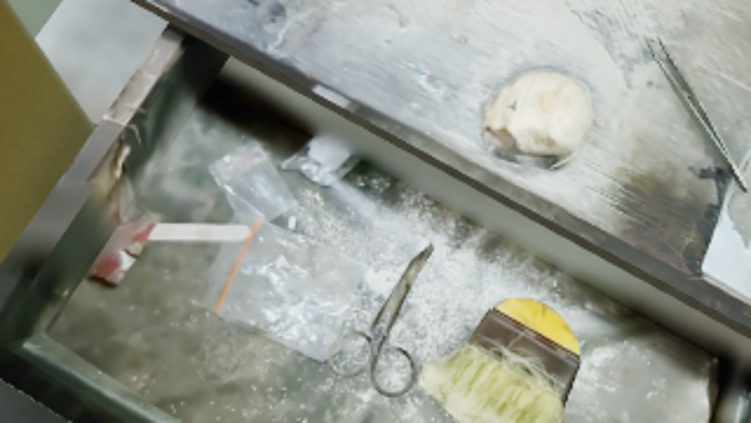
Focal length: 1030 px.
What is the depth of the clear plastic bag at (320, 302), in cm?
70.1
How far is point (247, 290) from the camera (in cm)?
69.7
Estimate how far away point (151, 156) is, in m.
0.711
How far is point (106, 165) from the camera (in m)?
0.654
